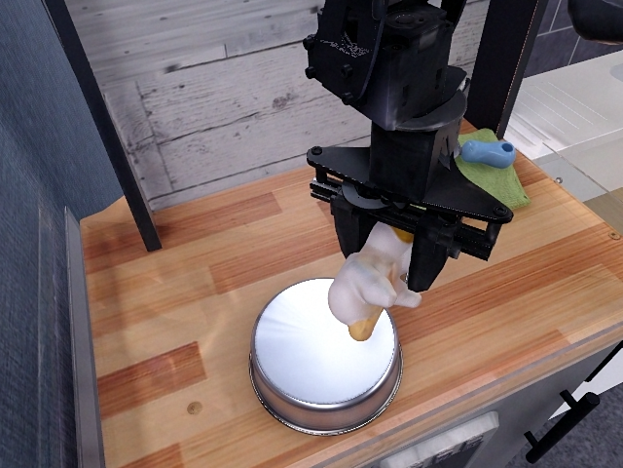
Q1. Identify whichever of pixel <339, 296> and the scoop at <490, 156> lies farther from the camera.
A. the scoop at <490, 156>
B. pixel <339, 296>
A1. A

Q2. What is the distance between the camera and pixel <446, 280>?
A. 14.1 centimeters
B. 9.3 centimeters
C. 21.4 centimeters
D. 32.6 centimeters
A2. D

Q3. the depth at pixel <458, 343>?
A. 15.3 centimeters
B. 4.2 centimeters
C. 8.0 centimeters
D. 29.2 centimeters
A3. D

Q4. depth from camera for pixel <591, 407>
A. 21.2 centimeters
B. 6.3 centimeters
C. 38.8 centimeters
D. 11.6 centimeters
A4. C

Q5. If I drew a straight line from the scoop at <490, 156> to pixel <339, 296>, how long would it be?
A. 97.4 centimeters
B. 22.5 centimeters
C. 36.6 centimeters
D. 59.7 centimeters
A5. B

Q6. What's the depth of pixel <483, 413> in this frame?
A. 120.0 centimeters
B. 20.4 centimeters
C. 66.5 centimeters
D. 36.8 centimeters
A6. D

Q7. From where this photo was taken, how far away is pixel <323, 396>?
A. 121.5 centimeters
B. 41.6 centimeters
C. 24.4 centimeters
D. 71.1 centimeters
A7. C

Q8. Find out if pixel <355, 276> is farther than 13 centimeters from the camera
A. Yes
B. No
A8. A

